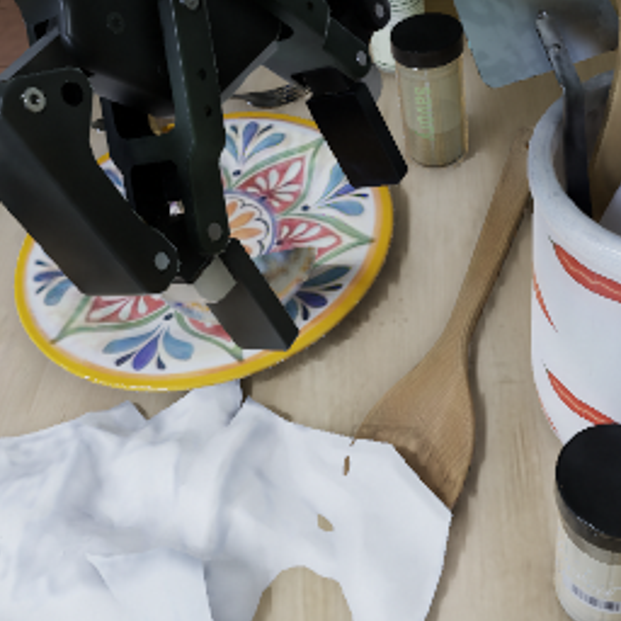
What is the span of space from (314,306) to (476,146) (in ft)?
0.648

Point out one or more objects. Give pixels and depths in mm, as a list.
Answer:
- crumpled white paper towel [146,573]: 435 mm
- black-lidded spice jar [619,580]: 364 mm

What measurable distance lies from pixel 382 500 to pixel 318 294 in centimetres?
14.8

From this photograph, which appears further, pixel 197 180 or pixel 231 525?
pixel 231 525

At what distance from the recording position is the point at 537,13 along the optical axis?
0.374 meters

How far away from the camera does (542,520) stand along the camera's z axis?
0.452 meters

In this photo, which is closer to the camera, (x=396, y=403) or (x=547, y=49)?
(x=547, y=49)

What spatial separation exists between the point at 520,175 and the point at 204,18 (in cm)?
42.9

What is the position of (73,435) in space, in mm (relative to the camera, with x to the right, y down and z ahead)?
(-137, 71, 519)

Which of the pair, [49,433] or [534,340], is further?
[49,433]

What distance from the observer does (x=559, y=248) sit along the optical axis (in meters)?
0.363

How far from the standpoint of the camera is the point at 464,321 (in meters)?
0.529

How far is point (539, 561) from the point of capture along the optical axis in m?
0.440

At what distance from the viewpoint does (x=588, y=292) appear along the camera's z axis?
36.0cm

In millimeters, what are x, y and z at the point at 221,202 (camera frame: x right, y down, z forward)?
(-23, -28, 221)

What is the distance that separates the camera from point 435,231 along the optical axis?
1.952ft

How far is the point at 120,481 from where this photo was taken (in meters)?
0.502

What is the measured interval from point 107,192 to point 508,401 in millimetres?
352
